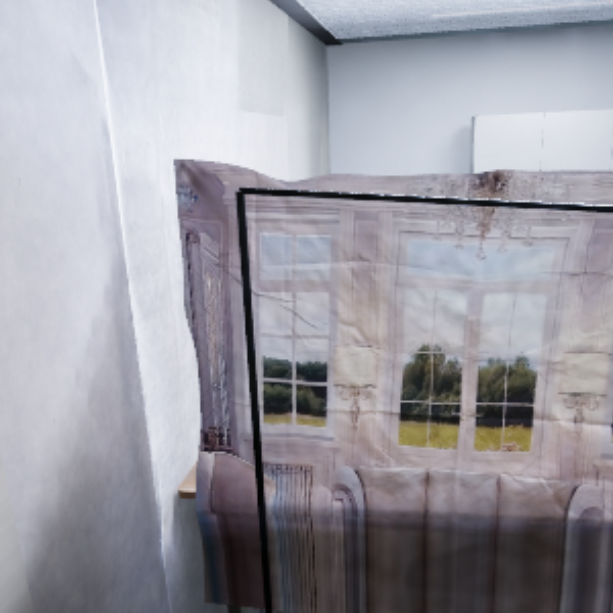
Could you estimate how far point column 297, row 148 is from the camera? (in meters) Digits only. 3.69
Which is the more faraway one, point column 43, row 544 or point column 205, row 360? point column 205, row 360
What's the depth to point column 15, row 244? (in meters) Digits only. 1.11
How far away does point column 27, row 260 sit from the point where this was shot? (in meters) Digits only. 1.14
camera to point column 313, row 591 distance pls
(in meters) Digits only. 1.88
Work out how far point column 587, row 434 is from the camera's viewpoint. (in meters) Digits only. 1.67
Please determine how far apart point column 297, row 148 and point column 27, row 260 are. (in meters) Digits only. 2.70
